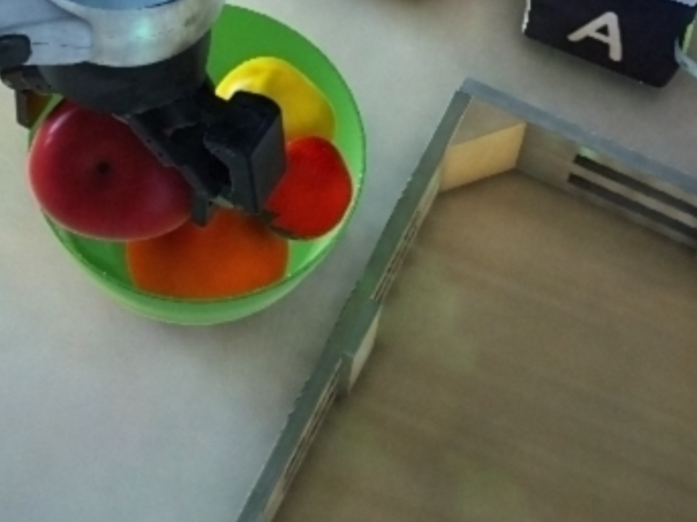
Q: i need the depth for the point at (533, 33)
Roughly is fine.
A: Around 1.5 metres
Q: From the camera, how far is the point at (279, 135)? Roughly is fine.
A: Around 1.3 metres
Q: Checking: how far is the point at (35, 352) from my camera right now? Roughly is fine.
A: Around 1.5 metres
